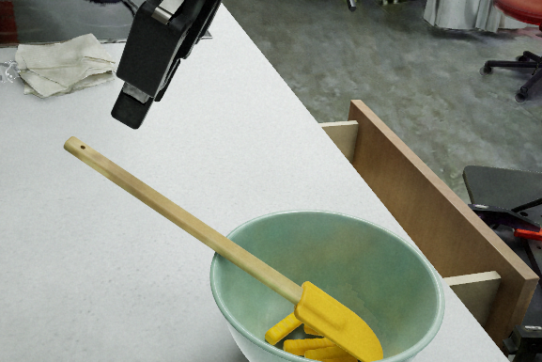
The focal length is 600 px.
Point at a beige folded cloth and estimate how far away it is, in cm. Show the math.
Position in the image: (88, 57)
Edges: (18, 73), (112, 59)
Span in the image = sqrt((112 - 18)^2 + (73 - 59)^2) = 95 px
True span: about 14.9 cm
Distance = focal length * true span / span in the image = 600 * 14.9 / 95 = 94.1 cm
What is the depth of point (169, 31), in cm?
31.7
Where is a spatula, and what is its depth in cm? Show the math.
Position in the image: (329, 317)
Edges: (68, 138), (383, 355)
Span in the image = sqrt((383 - 68)^2 + (355 - 138)^2) = 383 px
True span: about 28.9 cm
Distance = focal length * true span / span in the image = 600 * 28.9 / 383 = 45.3 cm
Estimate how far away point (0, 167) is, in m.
0.714
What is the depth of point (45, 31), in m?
1.128
